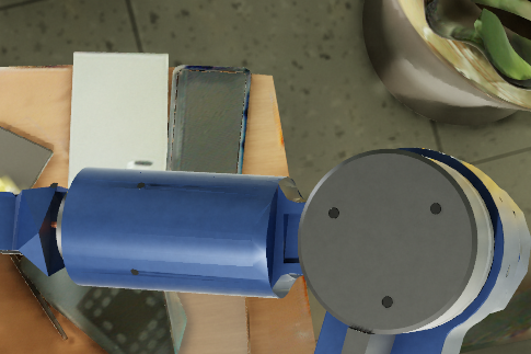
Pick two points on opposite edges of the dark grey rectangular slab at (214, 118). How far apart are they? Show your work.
Real span ≈ 5.9 cm
Edges: (169, 116), (247, 121)
Apparent span = √((247 − 169)² + (121 − 116)²) = 78 px
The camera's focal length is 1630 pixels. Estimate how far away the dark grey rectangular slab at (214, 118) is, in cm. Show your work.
Distance = focal length × real span ÷ apparent span = 1630 × 5.9 ÷ 78 = 123.3 cm
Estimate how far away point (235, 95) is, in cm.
126.9
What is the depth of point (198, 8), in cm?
203.6
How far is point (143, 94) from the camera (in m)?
1.260
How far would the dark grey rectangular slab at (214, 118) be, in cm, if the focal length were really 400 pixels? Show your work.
Distance = focal length × real span ÷ apparent span = 400 × 5.9 ÷ 78 = 30.3 cm
